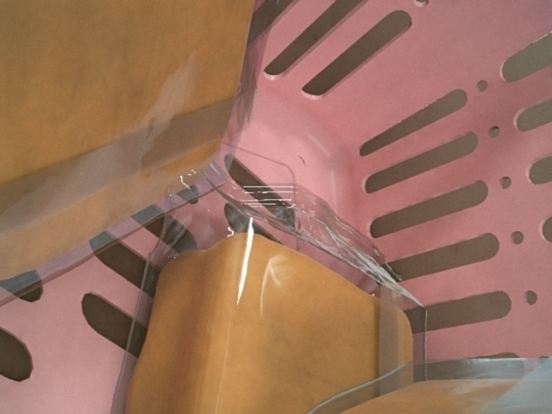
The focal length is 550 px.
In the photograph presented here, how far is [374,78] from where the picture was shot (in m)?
0.200

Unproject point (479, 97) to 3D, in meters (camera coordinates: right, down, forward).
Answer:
(0.069, -0.037, 0.185)

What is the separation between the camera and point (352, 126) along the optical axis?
0.708 feet

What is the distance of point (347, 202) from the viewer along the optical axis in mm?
217

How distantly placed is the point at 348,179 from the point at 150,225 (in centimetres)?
8.9

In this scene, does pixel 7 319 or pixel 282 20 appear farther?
pixel 282 20

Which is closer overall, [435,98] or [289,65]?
[435,98]

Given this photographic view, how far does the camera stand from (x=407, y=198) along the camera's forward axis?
0.197m

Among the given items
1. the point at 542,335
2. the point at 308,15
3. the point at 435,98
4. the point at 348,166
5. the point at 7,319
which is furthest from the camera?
the point at 348,166

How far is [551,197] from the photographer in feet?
0.524

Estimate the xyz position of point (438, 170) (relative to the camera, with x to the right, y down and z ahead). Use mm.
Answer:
(57, -13, 190)

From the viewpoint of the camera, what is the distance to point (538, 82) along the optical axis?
0.171 m

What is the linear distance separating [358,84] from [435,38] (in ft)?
0.105

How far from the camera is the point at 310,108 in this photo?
214 mm

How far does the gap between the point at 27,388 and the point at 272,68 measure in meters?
0.152

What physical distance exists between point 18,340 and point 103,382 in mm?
23

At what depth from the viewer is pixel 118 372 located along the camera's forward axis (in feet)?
0.464

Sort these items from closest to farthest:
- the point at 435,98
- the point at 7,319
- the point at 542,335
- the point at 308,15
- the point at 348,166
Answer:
the point at 7,319
the point at 542,335
the point at 308,15
the point at 435,98
the point at 348,166

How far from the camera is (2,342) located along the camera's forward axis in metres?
0.128

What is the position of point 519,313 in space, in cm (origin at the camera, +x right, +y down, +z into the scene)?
(7.1, 3.1, 15.8)

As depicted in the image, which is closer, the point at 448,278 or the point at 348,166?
the point at 448,278

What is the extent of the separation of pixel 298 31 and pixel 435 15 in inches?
1.77

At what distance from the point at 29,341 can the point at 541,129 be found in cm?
15.5
